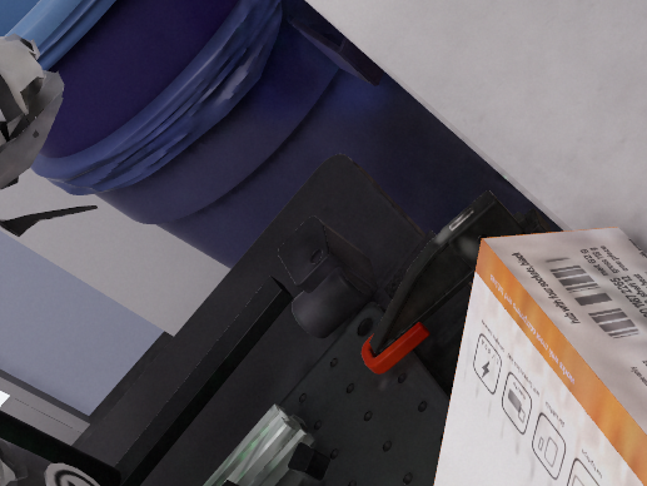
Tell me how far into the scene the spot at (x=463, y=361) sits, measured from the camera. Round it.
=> 12in
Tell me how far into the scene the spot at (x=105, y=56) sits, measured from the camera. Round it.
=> 48in
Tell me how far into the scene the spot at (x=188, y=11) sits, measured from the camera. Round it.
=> 48in
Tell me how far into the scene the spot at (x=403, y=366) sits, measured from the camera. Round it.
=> 22in
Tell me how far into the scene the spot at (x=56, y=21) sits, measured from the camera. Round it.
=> 45in
